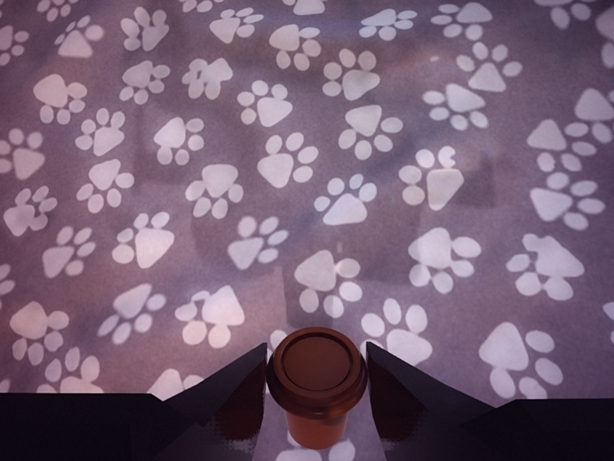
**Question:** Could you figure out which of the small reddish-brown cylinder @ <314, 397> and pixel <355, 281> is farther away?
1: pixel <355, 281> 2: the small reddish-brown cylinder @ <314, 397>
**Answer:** 1

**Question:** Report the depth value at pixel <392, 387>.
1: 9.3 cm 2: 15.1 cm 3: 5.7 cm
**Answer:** 1

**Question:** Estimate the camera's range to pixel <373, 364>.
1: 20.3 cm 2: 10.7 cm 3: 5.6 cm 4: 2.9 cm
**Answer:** 2

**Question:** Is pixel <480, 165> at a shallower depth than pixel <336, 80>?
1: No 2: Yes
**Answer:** 2

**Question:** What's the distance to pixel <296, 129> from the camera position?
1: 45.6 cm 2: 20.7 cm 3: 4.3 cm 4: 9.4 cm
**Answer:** 2

